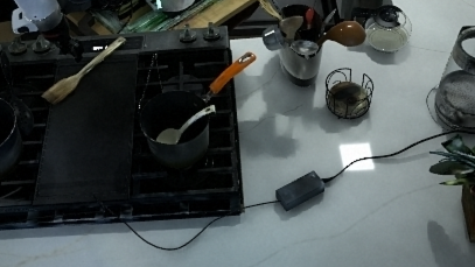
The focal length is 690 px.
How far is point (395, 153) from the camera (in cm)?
171.2
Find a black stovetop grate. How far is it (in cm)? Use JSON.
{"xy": [11, 183], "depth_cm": 171.9}
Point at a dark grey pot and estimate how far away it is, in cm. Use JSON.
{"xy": [186, 153], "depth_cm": 166.3}
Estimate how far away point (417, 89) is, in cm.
187.1
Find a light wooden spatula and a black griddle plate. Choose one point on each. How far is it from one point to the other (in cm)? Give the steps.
Light wooden spatula: at (53, 98), depth: about 190.5 cm
Black griddle plate: at (86, 126), depth: about 183.5 cm
Offset across the image: about 12.6 cm
Depth offset = 190.5 - 183.5 = 7.0 cm
Distance = sqrt(offset across the image^2 + depth offset^2) = sqrt(12.6^2 + 7.0^2) = 14.4 cm
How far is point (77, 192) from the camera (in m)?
1.693
